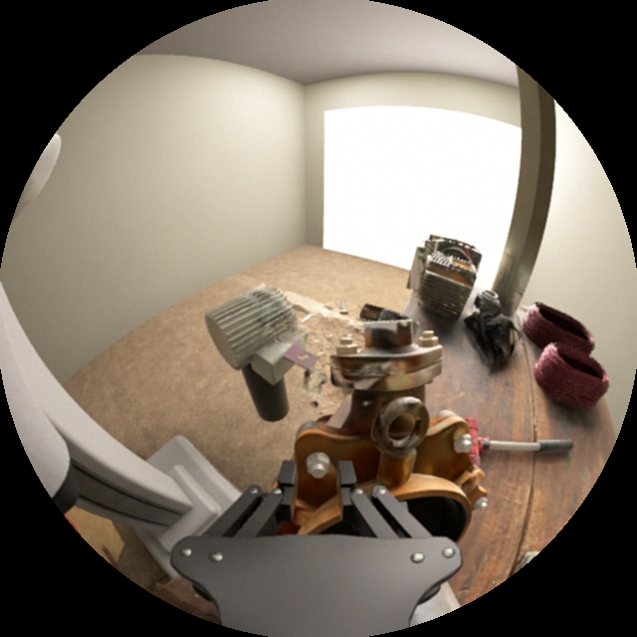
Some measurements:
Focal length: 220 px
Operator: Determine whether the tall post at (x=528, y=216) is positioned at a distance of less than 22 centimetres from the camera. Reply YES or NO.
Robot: NO
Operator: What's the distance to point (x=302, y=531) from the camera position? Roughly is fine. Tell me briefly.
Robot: Point (x=302, y=531) has a depth from the camera of 9 centimetres.
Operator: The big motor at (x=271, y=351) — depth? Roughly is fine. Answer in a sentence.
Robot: Seen from the camera, the big motor at (x=271, y=351) lies at a depth of 77 centimetres.
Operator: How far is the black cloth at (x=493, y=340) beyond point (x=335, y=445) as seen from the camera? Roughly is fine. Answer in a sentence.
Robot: From the camera, the black cloth at (x=493, y=340) is more distant than point (x=335, y=445) by 28 centimetres.
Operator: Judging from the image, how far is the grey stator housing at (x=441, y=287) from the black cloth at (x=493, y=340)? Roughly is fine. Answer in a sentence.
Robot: As the crow flies, the grey stator housing at (x=441, y=287) to the black cloth at (x=493, y=340) is 18 centimetres.
